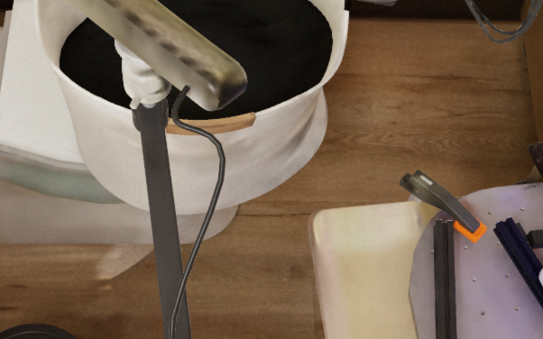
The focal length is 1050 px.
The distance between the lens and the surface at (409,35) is 237 cm.
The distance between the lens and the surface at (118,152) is 146 cm.
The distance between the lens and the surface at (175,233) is 81 cm.
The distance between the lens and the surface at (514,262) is 120 cm.
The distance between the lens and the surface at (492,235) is 122 cm.
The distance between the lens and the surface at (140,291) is 204 cm.
